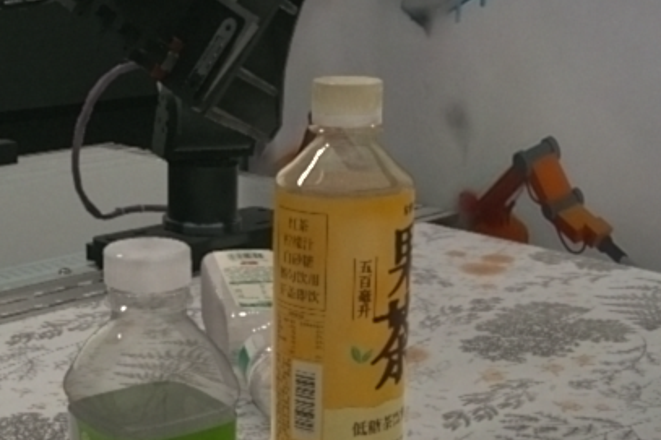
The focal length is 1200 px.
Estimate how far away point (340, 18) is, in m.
1.31
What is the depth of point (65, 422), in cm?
71.0
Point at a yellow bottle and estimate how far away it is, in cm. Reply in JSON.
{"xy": [333, 317], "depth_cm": 52.3}
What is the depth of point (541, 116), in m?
1.16
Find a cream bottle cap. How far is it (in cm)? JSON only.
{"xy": [354, 90], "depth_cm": 50.6}
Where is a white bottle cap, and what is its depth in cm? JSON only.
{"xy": [124, 262], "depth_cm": 43.8}
